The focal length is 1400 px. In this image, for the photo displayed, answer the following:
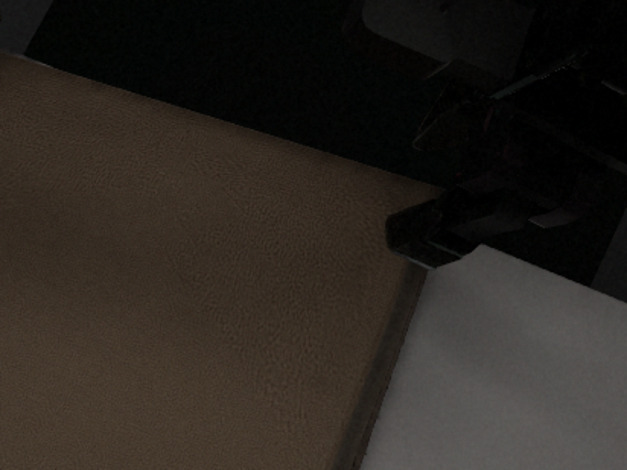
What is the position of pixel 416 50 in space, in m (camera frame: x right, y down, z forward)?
(0.044, -0.080, 0.616)

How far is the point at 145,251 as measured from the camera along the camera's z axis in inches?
33.42

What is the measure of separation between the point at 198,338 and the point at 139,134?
13.7cm

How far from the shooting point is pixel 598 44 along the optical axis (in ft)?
1.89

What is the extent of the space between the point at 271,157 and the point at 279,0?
583 mm

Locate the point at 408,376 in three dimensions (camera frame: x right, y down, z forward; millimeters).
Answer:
(56, 83, 824)

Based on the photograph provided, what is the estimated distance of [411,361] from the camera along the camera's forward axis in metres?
0.83

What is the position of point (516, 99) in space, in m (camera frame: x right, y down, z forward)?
(0.091, -0.061, 0.643)

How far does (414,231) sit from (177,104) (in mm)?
661

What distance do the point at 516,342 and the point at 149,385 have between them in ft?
0.71

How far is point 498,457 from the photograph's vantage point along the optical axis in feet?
2.65

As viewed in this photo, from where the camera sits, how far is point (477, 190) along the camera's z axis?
701 millimetres

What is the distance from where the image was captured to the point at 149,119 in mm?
873

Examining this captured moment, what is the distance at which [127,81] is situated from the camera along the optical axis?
139.3cm

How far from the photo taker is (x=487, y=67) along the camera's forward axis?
0.62m

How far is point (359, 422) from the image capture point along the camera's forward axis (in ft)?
2.66
